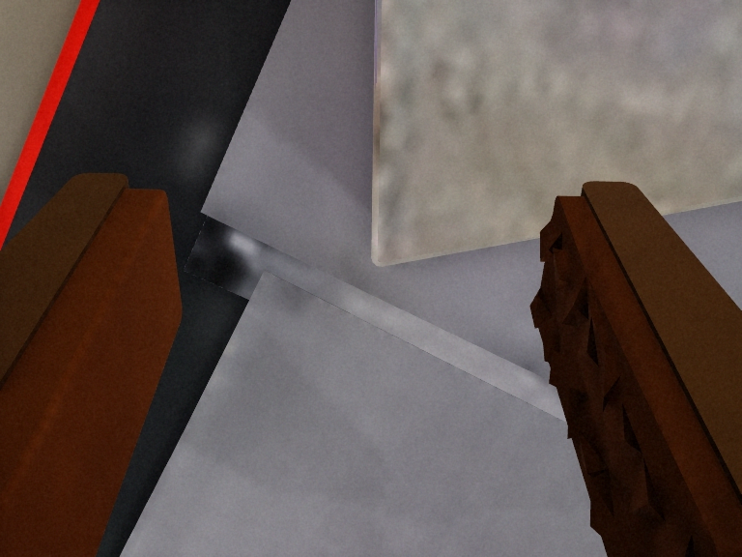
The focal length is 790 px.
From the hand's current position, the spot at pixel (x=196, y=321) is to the left.
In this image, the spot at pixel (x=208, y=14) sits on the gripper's left.
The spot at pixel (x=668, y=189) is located 5 cm from the end effector's fingertips.
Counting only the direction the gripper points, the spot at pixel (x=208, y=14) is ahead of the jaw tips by 7 cm.
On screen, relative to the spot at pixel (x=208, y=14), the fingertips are lower.
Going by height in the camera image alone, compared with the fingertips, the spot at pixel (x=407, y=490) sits lower.
